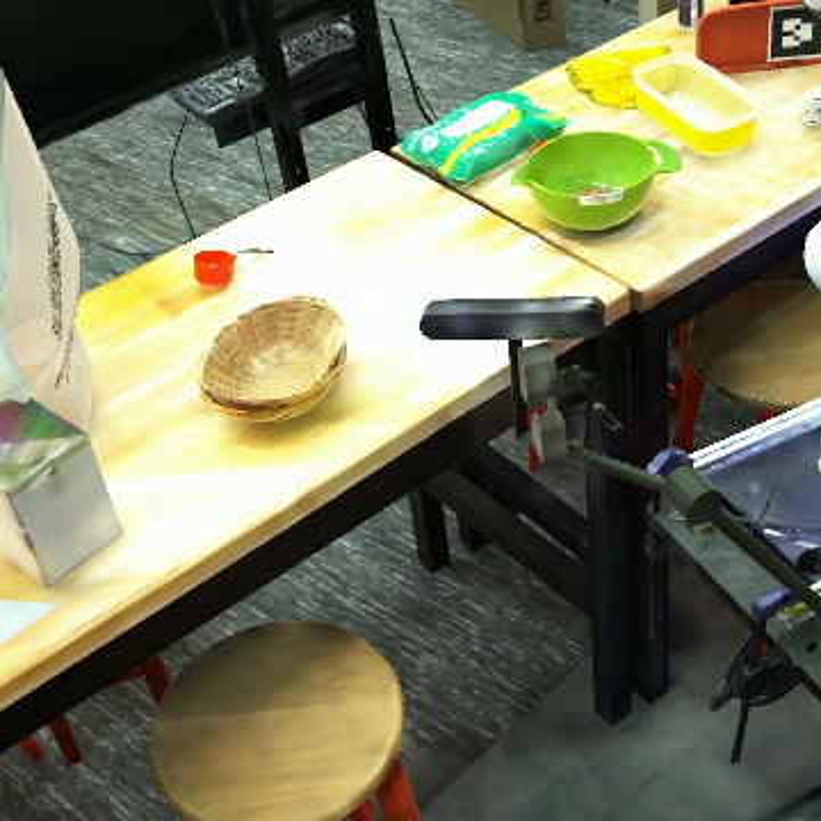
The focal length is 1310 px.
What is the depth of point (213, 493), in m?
1.605
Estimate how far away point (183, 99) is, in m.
2.910
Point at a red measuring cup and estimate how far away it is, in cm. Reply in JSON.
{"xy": [206, 270], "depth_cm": 191.7}
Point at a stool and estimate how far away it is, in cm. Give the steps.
Position in the image: (288, 728)
Edge pixels: (153, 720), (405, 720)
Size in pixels = 405 - 153 = 252 px
Actual size ≈ 34.0 cm
Distance from the camera = focal length · actual size / size in pixels = 1310 · 34.0 / 252 = 176.7 cm
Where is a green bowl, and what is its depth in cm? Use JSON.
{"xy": [621, 160], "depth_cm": 198.8}
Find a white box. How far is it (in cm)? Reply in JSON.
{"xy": [58, 509], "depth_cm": 147.6}
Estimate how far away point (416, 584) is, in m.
2.756
